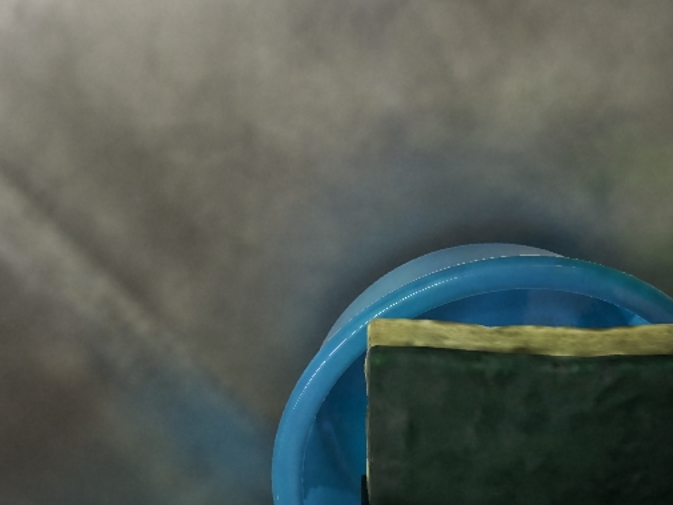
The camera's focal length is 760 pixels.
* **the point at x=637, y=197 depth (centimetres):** 21
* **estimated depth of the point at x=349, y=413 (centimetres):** 23
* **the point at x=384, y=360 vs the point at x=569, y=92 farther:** point at x=569, y=92
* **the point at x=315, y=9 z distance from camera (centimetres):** 19
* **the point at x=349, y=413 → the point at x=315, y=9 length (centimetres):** 12
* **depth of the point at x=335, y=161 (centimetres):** 20
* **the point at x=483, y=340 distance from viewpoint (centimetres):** 14
